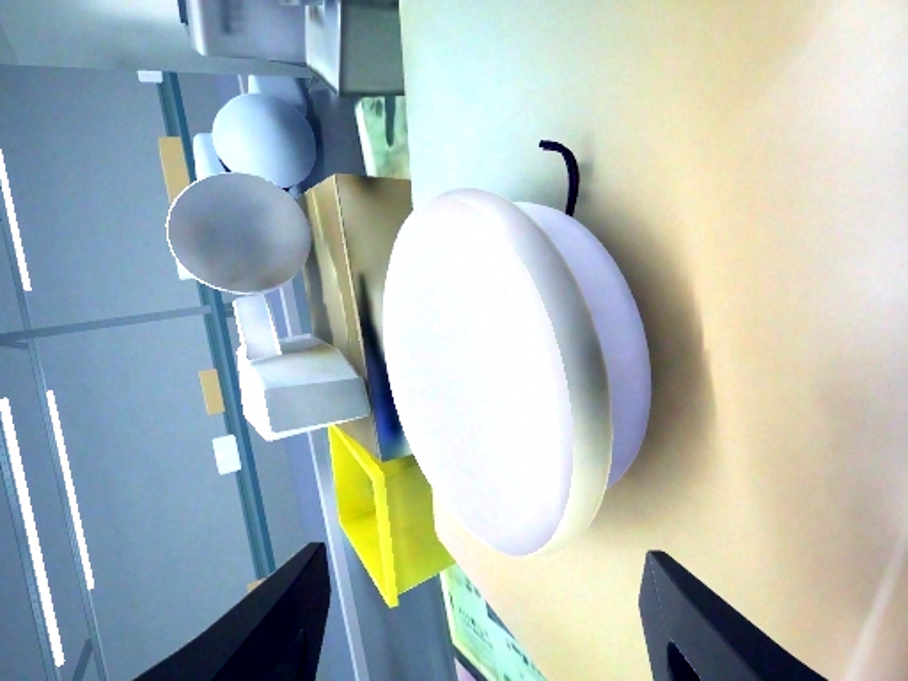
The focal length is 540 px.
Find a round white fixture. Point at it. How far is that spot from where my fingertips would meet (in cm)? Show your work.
Where the fingertips would meet: pixel (483, 571), depth ≈ 10.3 cm
Round white fixture: pixel (474, 392), depth ≈ 15.6 cm
Ahead = object depth − fingertip depth = 15.6 − 10.3 = 5.3 cm
Right of the fingertips ≈ 0.0 cm
Down from the fingertips ≈ -2.9 cm
Total distance = √(ahead² + right² + down²) = √(5.3² + 0.0² + (-2.9)²) = 6.0 cm
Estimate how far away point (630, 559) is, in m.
0.17
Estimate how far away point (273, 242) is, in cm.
40.4
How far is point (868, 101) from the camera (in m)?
0.10
